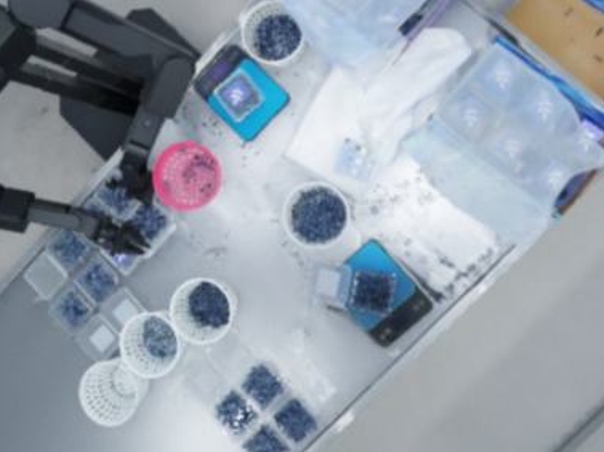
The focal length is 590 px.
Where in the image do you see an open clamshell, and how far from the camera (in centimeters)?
(119, 302), 182.3 centimeters

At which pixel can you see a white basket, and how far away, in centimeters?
(144, 383), 178.4 centimeters

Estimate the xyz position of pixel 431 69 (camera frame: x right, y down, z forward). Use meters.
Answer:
(0.351, -0.423, 1.586)

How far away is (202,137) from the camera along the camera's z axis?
175.7cm

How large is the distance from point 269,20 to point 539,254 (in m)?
1.48

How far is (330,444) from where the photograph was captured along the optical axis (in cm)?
263.7

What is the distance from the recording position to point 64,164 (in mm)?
2744

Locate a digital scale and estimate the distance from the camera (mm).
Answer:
(404, 313), 1681 mm

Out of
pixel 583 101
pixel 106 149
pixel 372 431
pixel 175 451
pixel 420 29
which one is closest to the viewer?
pixel 583 101

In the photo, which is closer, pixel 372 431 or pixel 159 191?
pixel 159 191

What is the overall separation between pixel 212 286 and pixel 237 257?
0.12 metres

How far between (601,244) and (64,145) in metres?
2.37

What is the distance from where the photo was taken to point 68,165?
8.997 ft

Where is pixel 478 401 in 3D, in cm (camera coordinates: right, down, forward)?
(70.4, 69.4, 253.5)

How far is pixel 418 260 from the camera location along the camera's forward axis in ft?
5.53

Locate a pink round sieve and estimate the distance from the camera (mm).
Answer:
(180,205), 1646 mm

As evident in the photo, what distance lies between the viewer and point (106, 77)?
77.24 inches

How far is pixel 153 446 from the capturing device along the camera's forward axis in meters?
1.84

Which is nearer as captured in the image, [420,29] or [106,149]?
[420,29]

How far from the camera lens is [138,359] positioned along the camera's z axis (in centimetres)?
175.1

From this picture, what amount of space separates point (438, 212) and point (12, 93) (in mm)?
2184

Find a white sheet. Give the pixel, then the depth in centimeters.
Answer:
[396,104], 160.4 centimeters

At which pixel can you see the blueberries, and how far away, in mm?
(314, 205), 1643 mm
